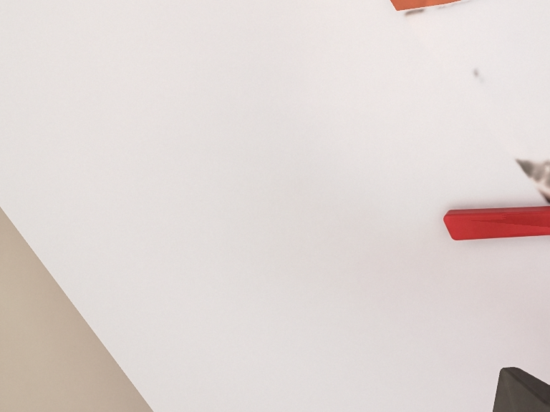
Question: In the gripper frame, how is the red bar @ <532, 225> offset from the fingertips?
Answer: 13.1 cm to the right; 5.8 cm down; 18.0 cm forward

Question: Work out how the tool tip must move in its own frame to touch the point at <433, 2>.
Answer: 8.1 cm to the right; 4.0 cm up; 20.6 cm forward

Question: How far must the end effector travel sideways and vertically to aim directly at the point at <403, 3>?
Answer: 6.9 cm to the right; 3.9 cm up

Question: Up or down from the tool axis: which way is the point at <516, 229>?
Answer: down

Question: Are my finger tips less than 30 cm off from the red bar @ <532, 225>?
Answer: yes

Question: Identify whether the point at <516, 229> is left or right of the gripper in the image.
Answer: right

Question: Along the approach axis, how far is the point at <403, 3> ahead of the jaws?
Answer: 21.4 cm

